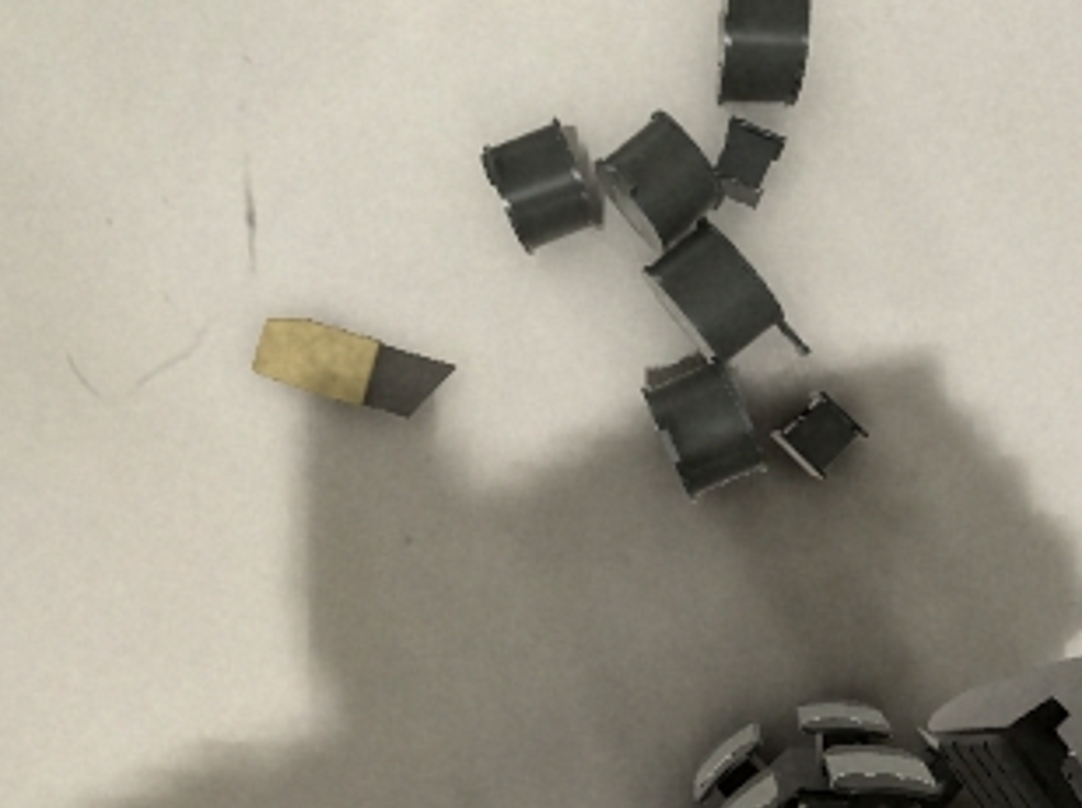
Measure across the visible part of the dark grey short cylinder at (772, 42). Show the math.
Physical span ≈ 2.2 cm
Edges: (718, 39), (808, 44)
Apparent span = sqrt((808 - 718)^2 + (44 - 39)^2) = 90 px
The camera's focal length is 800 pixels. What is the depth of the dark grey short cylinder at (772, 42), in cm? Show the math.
Depth = focal length * physical span / apparent span = 800 * 2.2 / 90 = 19.6 cm
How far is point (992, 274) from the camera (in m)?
0.216
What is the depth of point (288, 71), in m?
0.235
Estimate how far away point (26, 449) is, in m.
0.236
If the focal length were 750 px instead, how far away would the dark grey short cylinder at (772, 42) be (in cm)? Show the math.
Depth = focal length * physical span / apparent span = 750 * 2.2 / 90 = 18.3 cm
